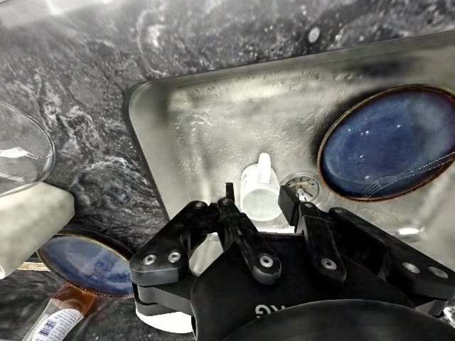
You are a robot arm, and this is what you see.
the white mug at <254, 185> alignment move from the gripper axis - 19 millimeters to the right, 44 millimeters down.
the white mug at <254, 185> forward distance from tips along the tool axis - 117 millimeters.
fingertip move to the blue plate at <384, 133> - 250 millimeters to the right, 45 millimeters up, 147 millimeters forward.
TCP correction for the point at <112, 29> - 141 millimeters to the left, 154 millimeters up.
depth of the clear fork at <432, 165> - 289 millimeters.
